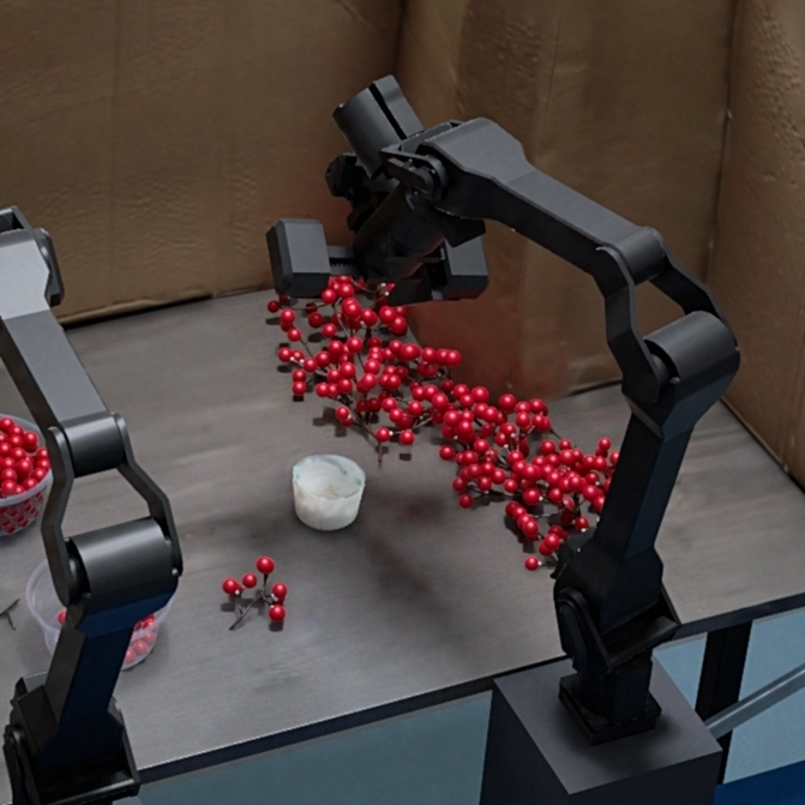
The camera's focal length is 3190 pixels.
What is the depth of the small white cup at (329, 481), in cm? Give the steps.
True size ~ 6.9 cm
Endpoints: (329, 454), (329, 530)
Size in the image = 530 - 454 = 76 px
Depth = focal length * true size / size in the image = 3190 * 6.9 / 76 = 289.6 cm
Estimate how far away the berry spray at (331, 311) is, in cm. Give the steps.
True size ~ 5.1 cm
Endpoints: (322, 332), (343, 284)
Size in the image = sqrt((343 - 322)**2 + (332 - 284)**2) = 52 px
Depth = focal length * true size / size in the image = 3190 * 5.1 / 52 = 312.9 cm
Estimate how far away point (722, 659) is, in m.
3.002
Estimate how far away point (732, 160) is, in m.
2.817
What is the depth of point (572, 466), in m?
2.815
